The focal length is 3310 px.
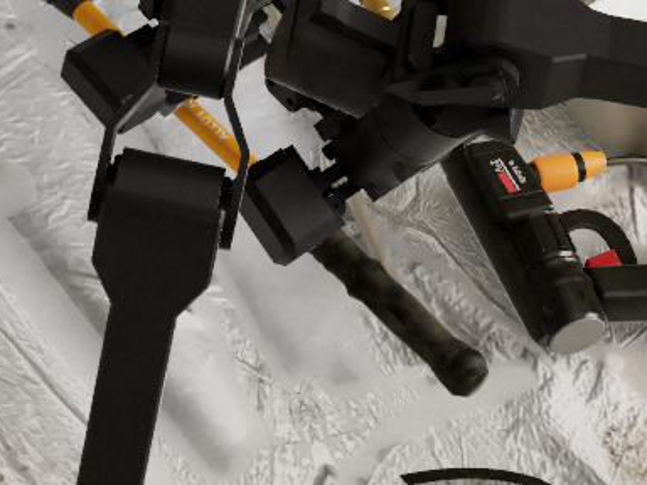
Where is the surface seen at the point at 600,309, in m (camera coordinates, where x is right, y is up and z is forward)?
(0.191, -0.046, 2.276)

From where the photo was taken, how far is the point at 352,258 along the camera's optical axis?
6.999 feet

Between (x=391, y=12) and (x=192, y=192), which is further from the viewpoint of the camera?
(x=391, y=12)

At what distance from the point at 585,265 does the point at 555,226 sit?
35 mm

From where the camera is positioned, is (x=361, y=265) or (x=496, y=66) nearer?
(x=496, y=66)

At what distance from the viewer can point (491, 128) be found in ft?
6.37

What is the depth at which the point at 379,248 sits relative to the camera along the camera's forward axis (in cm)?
232.4

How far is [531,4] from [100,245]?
284 mm

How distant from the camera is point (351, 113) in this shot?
1.95m

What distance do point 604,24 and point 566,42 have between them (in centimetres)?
3.1

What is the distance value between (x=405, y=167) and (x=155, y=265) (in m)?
0.20

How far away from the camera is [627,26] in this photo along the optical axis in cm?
191.0

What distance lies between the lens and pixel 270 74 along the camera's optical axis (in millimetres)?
1933

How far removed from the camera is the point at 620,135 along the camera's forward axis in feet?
7.89

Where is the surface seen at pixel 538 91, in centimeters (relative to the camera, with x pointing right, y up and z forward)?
(12.3, 8.7, 190.1)

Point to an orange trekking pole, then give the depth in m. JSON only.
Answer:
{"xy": [422, 324], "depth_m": 2.107}

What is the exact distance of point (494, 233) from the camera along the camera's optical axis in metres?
2.31

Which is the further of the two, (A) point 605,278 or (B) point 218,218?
(A) point 605,278

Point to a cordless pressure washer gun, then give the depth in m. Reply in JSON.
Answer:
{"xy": [545, 290], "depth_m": 2.278}
